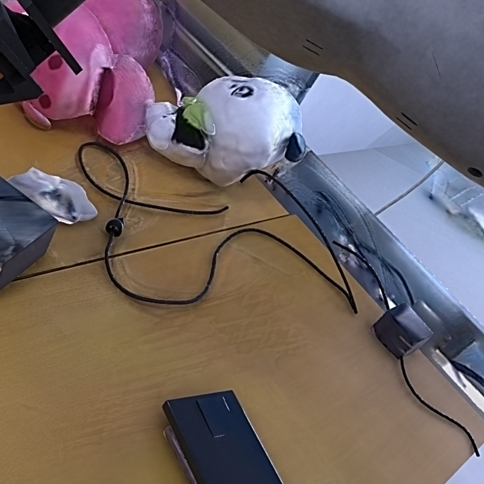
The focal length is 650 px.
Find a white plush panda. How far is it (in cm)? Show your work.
Position in the image: (265, 126)
Edge pixels: (160, 152), (299, 106)
Apparent size = sqrt((299 - 160)**2 + (152 - 106)**2) = 146 px
True size ~ 19.7 cm
Depth = focal length * true size / apparent size = 650 * 19.7 / 146 = 87.7 cm
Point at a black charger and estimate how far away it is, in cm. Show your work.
Position in the image: (391, 329)
Edge pixels: (384, 346), (417, 315)
Apparent size = sqrt((417 - 384)**2 + (346 - 315)**2) = 45 px
True size ~ 5.9 cm
Depth = focal length * true size / apparent size = 650 * 5.9 / 45 = 85.2 cm
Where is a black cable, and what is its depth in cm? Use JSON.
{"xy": [115, 232], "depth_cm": 72.1}
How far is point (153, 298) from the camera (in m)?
0.667
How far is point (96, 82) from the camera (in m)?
0.779
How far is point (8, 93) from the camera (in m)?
0.421
